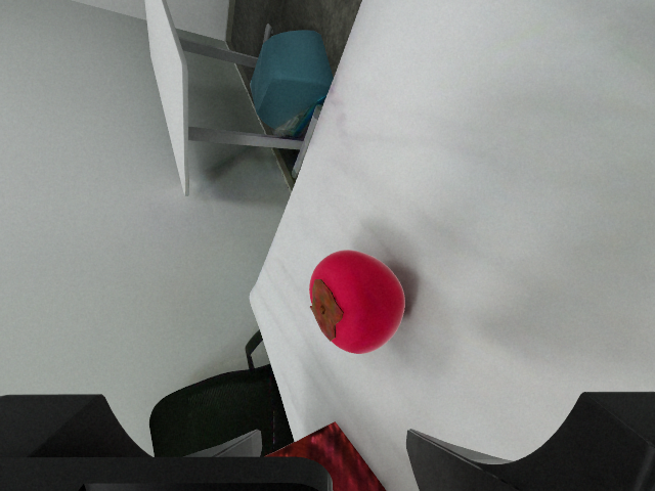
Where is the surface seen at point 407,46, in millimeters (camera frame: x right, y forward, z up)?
(56, 181, 138)

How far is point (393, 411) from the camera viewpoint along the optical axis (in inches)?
9.82

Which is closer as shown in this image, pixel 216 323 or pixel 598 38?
pixel 598 38

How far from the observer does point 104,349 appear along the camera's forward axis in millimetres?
1021

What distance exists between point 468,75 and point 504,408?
0.665 feet

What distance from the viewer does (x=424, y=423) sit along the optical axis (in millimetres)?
219

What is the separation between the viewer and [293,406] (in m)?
0.482

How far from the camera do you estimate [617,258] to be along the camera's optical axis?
0.113 metres

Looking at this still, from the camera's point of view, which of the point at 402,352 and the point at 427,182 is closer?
the point at 427,182

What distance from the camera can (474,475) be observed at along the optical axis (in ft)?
0.247

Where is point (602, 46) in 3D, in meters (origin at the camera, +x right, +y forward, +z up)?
(0.113, 0.108, 0.082)

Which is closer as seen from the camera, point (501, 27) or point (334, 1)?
point (501, 27)

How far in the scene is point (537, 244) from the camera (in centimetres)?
13.6

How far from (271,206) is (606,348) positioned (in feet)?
5.657

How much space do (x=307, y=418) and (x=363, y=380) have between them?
219 millimetres

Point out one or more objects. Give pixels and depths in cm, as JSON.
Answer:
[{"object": "red persimmon", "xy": [352, 306], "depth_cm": 17.9}]

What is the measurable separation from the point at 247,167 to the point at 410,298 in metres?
1.840

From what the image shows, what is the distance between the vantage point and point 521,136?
0.135m
